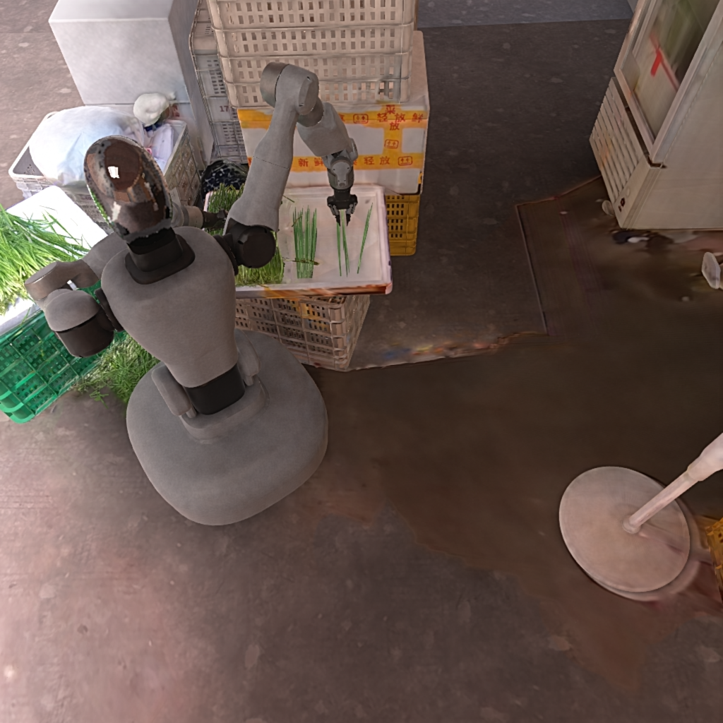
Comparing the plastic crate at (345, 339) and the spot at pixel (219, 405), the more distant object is the plastic crate at (345, 339).
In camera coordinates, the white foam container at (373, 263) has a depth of 190 centimeters.
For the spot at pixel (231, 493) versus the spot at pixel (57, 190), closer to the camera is the spot at pixel (231, 493).
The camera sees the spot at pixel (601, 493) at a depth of 182 centimeters.
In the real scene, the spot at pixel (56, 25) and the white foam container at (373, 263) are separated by 151 centimeters, point to point.
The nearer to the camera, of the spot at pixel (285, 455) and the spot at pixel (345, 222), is the spot at pixel (285, 455).
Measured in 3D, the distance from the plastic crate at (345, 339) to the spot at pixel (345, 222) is 39 centimeters.
